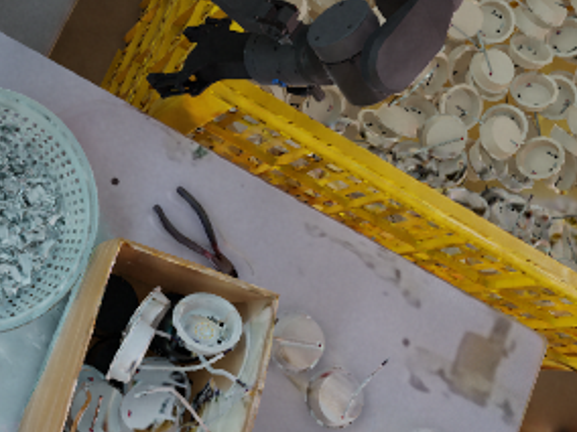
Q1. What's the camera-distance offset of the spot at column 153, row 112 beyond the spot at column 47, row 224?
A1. 0.30 m.

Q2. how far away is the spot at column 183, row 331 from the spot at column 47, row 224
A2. 0.19 m.

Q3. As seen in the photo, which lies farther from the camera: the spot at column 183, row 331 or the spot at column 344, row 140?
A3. The spot at column 344, row 140.

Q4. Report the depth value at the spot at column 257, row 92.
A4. 1.25 m.

